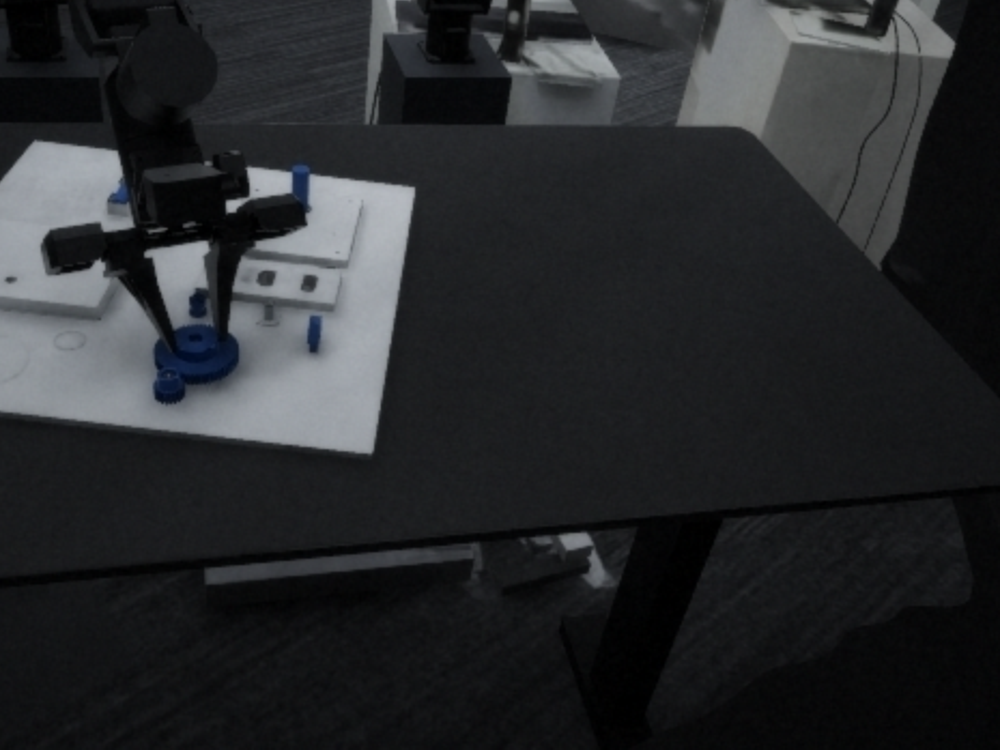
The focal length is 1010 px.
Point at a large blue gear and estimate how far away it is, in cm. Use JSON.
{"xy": [216, 355], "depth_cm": 76.5}
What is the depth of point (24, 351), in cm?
76.5
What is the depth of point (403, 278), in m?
0.909
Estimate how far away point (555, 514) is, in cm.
70.3
